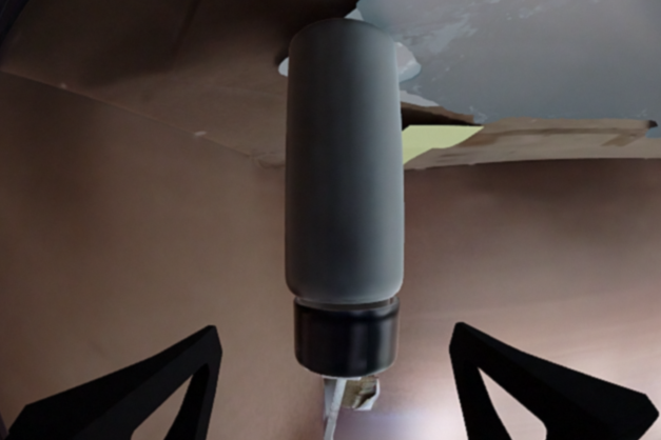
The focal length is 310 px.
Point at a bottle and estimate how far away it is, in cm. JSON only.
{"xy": [356, 197], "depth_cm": 13.9}
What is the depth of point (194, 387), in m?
0.093
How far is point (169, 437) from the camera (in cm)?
7.9
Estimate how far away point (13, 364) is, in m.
0.120
